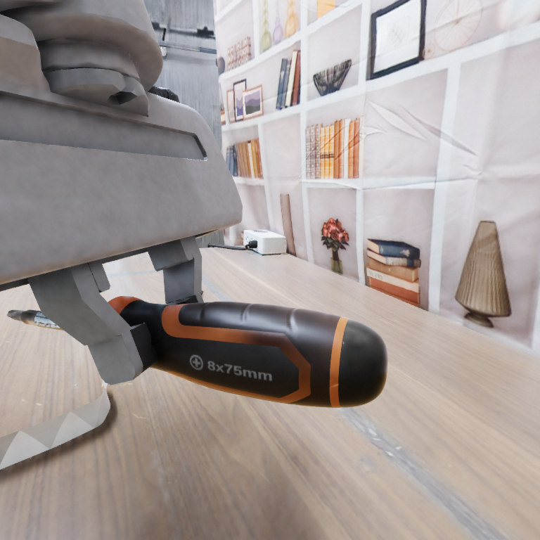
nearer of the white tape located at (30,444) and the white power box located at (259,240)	The white tape.
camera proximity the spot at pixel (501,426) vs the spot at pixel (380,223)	The spot at pixel (501,426).
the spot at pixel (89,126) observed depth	14.4 cm.
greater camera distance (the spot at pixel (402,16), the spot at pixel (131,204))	The spot at pixel (402,16).
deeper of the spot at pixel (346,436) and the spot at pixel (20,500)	The spot at pixel (346,436).
